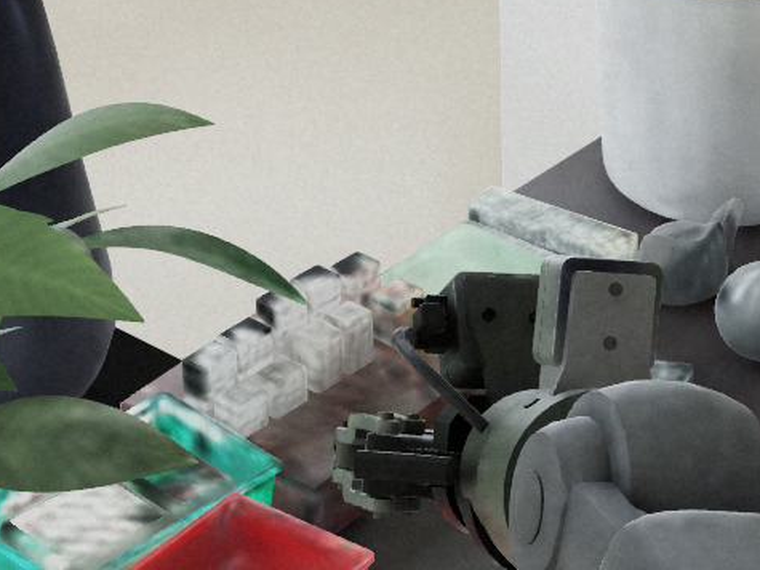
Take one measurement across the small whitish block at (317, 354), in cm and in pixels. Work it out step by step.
Physical size ≈ 3.9 cm
Opposite edges: (317, 319), (317, 393)
Apparent size = 393 - 319 = 74 px
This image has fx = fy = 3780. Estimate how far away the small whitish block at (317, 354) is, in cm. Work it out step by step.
Depth = focal length * physical size / apparent size = 3780 * 3.9 / 74 = 199.2 cm
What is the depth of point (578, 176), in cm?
227.9
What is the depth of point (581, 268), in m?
1.398
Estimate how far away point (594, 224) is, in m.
2.185
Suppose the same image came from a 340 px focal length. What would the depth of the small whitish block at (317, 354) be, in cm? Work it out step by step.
Depth = focal length * physical size / apparent size = 340 * 3.9 / 74 = 17.9 cm
